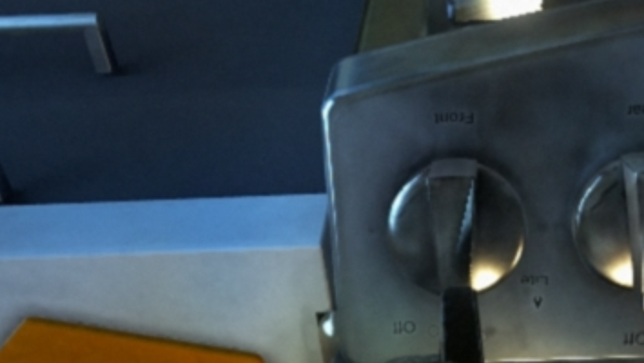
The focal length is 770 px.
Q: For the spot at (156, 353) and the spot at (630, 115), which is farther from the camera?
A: The spot at (156, 353)
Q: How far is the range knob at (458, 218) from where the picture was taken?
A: 25.4 centimetres
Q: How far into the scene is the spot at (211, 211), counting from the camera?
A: 35.6 centimetres
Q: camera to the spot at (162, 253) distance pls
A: 33.5 centimetres
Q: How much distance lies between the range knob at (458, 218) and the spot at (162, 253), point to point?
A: 13.8 centimetres
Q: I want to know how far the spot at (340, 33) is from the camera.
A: 58.5 centimetres
